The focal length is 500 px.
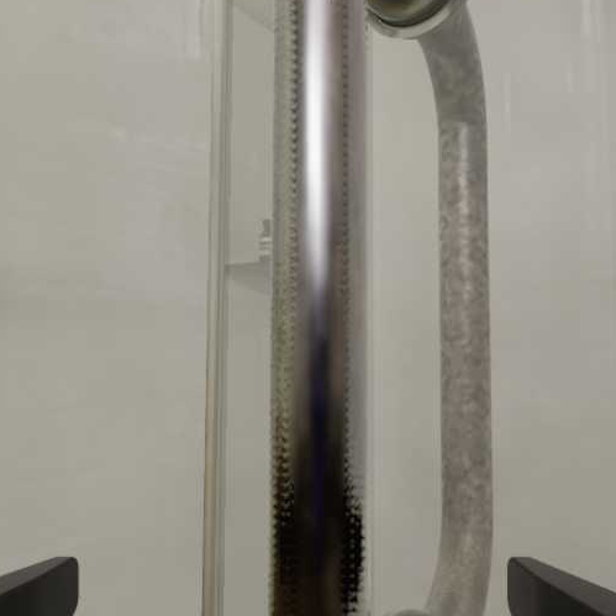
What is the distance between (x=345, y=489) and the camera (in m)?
0.08

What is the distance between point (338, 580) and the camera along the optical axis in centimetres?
8.2

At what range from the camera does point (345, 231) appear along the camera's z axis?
87mm

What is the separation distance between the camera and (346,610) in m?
0.08

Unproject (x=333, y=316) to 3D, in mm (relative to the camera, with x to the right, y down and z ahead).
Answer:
(5, 2, 85)

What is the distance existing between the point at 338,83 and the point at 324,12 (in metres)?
0.01

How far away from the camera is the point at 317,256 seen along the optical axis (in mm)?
86

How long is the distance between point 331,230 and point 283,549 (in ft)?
0.18

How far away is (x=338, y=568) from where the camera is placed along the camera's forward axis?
0.08m

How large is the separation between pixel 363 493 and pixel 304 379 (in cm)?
2.3

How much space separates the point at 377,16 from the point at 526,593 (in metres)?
0.16

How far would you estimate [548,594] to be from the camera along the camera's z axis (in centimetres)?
8.0

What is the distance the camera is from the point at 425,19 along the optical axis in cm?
14.9

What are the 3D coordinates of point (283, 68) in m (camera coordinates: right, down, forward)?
(-0.004, -0.044, 0.092)

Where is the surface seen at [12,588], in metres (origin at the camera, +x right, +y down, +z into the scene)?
(-0.048, 0.046, 0.082)

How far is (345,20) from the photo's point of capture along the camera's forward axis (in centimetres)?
9.1
